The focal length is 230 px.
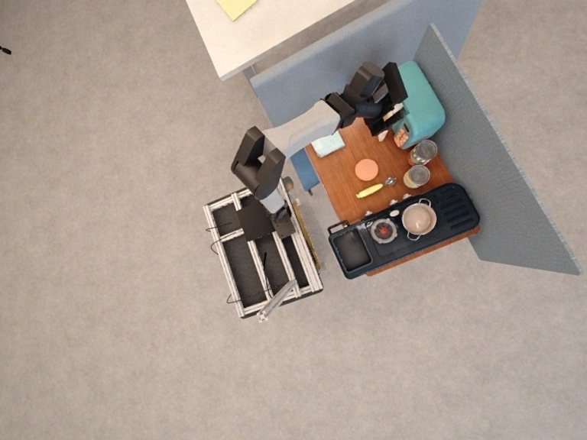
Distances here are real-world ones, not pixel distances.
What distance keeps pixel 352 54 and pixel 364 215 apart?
52.6 centimetres

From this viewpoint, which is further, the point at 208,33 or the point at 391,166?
the point at 208,33

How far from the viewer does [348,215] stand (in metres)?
0.854

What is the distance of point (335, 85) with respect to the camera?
2.753 ft

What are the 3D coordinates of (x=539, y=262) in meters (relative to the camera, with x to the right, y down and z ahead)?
(0.644, 0.111, 0.612)

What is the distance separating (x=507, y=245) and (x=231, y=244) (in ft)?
3.055

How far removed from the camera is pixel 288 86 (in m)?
0.769

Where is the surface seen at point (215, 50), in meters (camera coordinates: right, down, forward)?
(-0.324, -0.702, 0.964)

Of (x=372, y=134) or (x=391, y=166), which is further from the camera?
(x=391, y=166)

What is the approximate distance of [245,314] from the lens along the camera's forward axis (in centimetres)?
92.9

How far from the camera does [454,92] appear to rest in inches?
24.89

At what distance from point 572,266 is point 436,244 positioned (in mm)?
306

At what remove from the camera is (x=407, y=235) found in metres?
0.770

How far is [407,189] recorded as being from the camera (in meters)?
0.825

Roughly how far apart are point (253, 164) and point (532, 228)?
702 millimetres

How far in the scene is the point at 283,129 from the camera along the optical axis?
1.523ft

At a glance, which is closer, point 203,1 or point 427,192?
point 427,192
